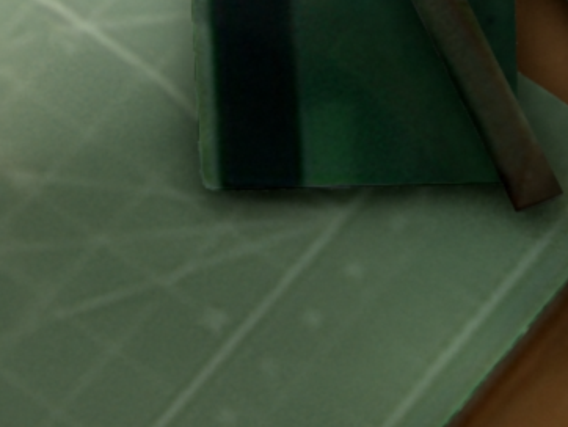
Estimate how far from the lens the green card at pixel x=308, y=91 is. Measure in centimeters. 59.4
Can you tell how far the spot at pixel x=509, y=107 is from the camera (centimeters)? 59.2
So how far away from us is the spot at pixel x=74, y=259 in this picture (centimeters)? 58.3
